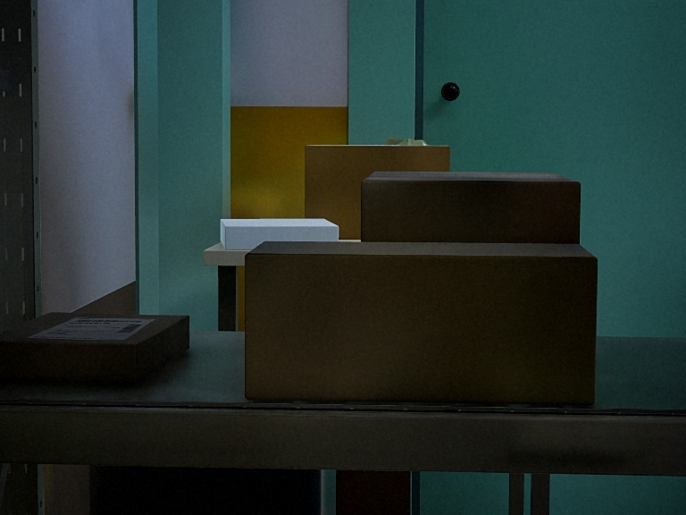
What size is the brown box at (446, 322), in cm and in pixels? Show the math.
True size: about 25.9 cm
Endpoints: (244, 321), (596, 324)
Apparent size = sqrt((596 - 244)^2 + (324 - 321)^2) = 352 px
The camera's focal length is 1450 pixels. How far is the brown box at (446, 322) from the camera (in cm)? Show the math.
Distance = focal length * true size / apparent size = 1450 * 25.9 / 352 = 106.7 cm
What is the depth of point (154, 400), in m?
1.08
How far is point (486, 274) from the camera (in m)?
1.06
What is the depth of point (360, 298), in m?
1.07
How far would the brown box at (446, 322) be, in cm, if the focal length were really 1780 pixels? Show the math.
Distance = focal length * true size / apparent size = 1780 * 25.9 / 352 = 131.0 cm
